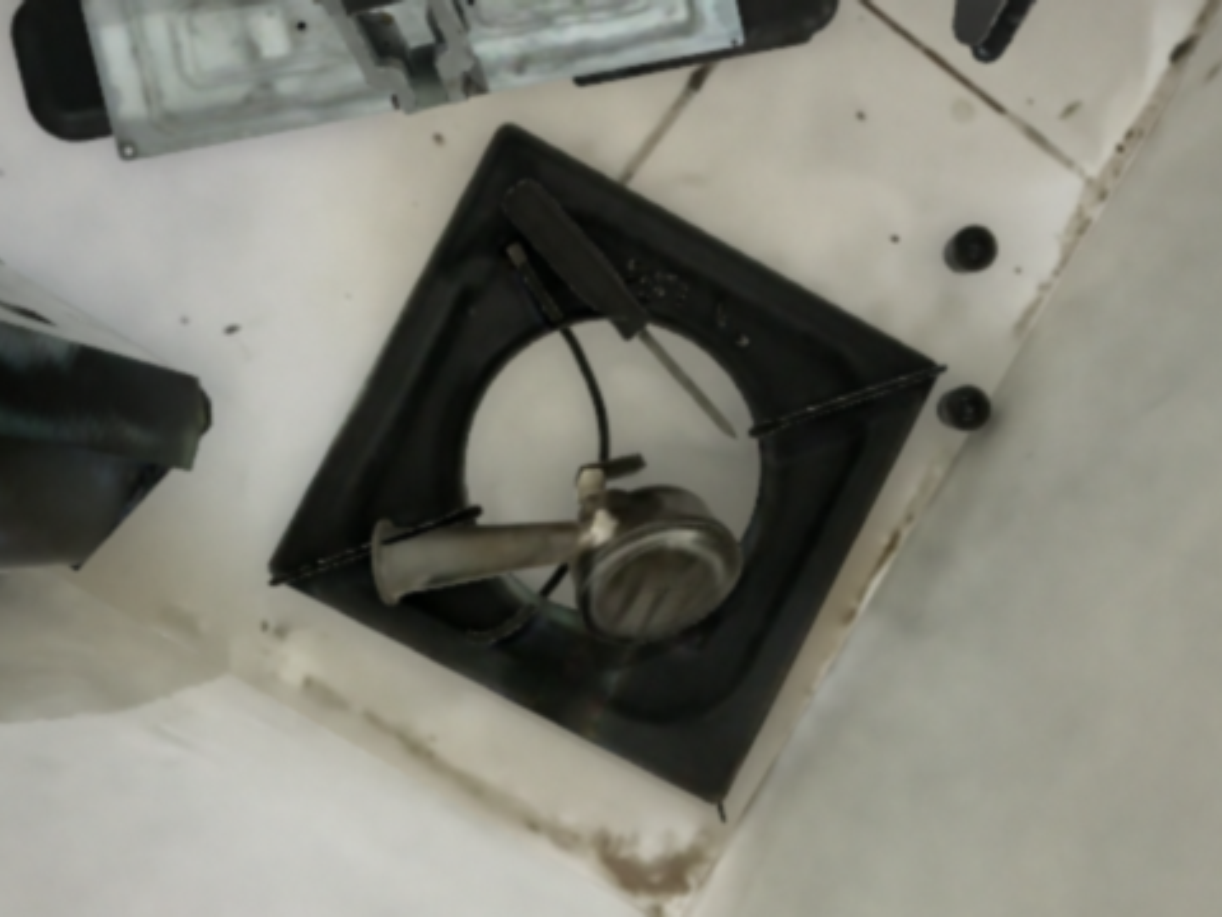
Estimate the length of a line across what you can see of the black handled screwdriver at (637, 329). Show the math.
True span: about 14.1 cm
Opposite edges: (513, 188), (735, 440)
Apparent span = sqrt((735 - 513)^2 + (440 - 188)^2) = 336 px
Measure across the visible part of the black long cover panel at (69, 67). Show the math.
True span: about 3.1 cm
Opposite edges: (20, 79), (96, 61)
Apparent span = sqrt((96 - 20)^2 + (79 - 61)^2) = 78 px
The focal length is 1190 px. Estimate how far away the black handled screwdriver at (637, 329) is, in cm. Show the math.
Depth = focal length * true span / apparent span = 1190 * 14.1 / 336 = 49.9 cm
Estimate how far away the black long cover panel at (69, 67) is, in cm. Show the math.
Depth = focal length * true span / apparent span = 1190 * 3.1 / 78 = 47.3 cm
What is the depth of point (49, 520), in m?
0.417
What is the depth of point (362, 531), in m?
0.505
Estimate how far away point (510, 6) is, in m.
0.501
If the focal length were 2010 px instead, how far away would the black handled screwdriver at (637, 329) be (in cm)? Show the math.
Depth = focal length * true span / apparent span = 2010 * 14.1 / 336 = 84.3 cm
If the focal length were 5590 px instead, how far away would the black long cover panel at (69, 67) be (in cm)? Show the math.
Depth = focal length * true span / apparent span = 5590 * 3.1 / 78 = 222.2 cm
